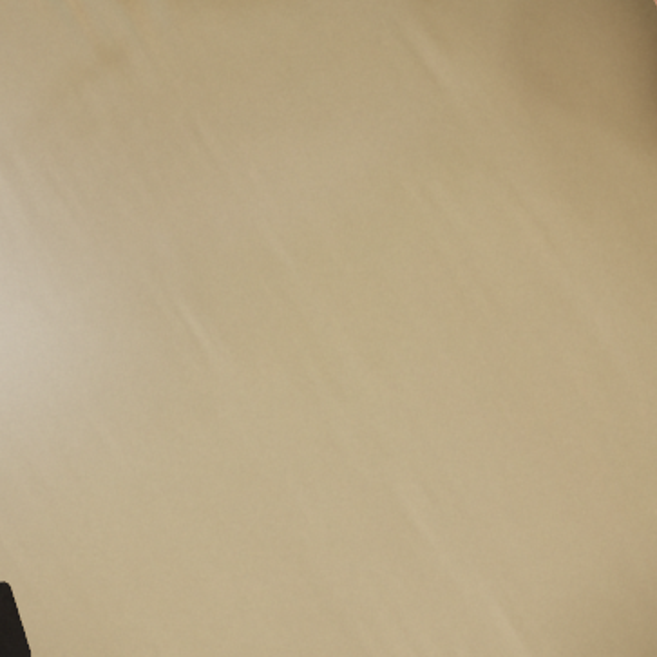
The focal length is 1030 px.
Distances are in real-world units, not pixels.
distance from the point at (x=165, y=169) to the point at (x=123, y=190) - 0.5 inches
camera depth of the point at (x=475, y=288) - 10.7 inches
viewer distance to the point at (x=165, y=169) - 11.1 inches
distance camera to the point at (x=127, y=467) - 10.8 inches
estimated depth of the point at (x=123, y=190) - 11.1 inches
